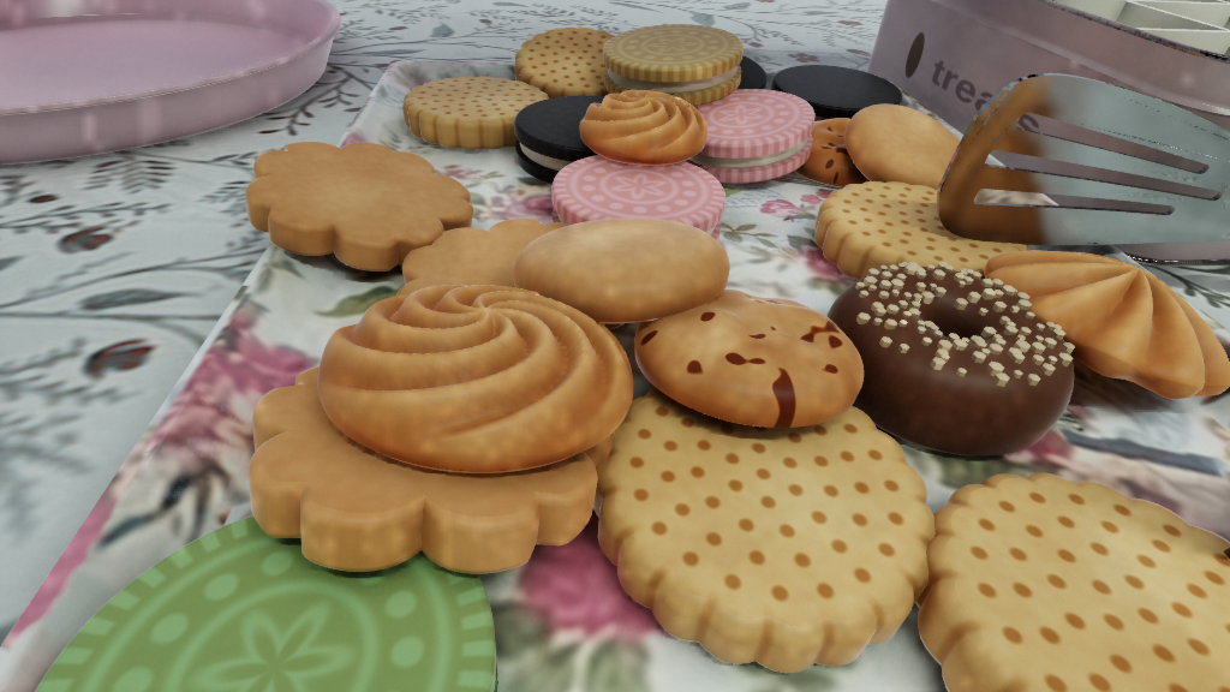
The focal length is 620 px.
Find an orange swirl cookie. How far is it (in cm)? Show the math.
Location: (399, 377)
Edge pixels: (317, 379), (633, 379)
Span in the image = 633 - 317 = 316 px
Real span ≈ 4.4 cm
Distance from the camera = focal length · real span / span in the image = 620 · 4.4 / 316 = 8.6 cm
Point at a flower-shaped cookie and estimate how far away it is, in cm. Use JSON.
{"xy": [323, 180], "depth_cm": 15.1}
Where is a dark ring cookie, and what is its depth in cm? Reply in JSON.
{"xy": [1014, 369], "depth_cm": 10.7}
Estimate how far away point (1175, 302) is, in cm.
11.8
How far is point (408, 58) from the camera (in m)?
0.297
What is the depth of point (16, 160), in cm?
18.8
